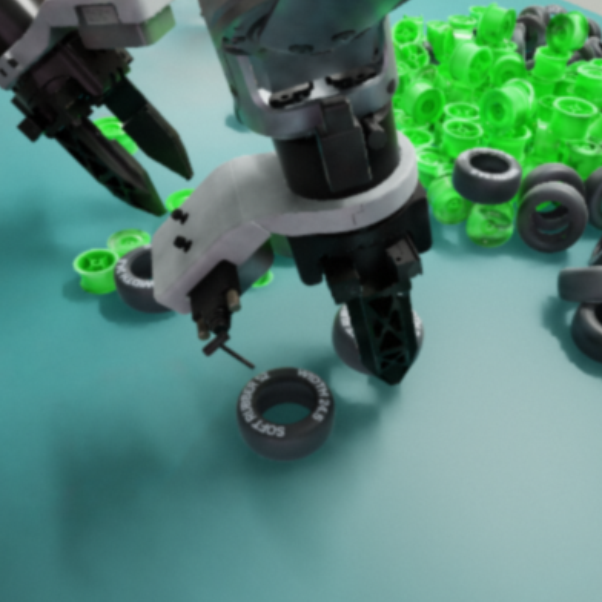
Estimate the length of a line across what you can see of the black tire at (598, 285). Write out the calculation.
True size ≈ 2.2 cm
Endpoints: (598, 265), (599, 302)
Size in the image = √((599 − 598)² + (302 − 265)²) = 37 px
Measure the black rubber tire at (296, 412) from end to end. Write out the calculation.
True size ≈ 4.8 cm
Endpoints: (236, 420), (334, 408)
Size in the image = √((334 − 236)² + (420 − 408)²) = 99 px
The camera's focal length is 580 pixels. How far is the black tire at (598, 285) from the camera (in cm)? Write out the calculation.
Distance = focal length × true size / size in the image = 580 × 2.2 / 37 = 34.5 cm
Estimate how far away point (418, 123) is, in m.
0.517
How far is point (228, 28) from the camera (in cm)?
13.5
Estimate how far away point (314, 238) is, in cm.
23.9
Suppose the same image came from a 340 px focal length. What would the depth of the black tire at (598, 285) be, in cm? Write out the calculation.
Distance = focal length × true size / size in the image = 340 × 2.2 / 37 = 20.2 cm
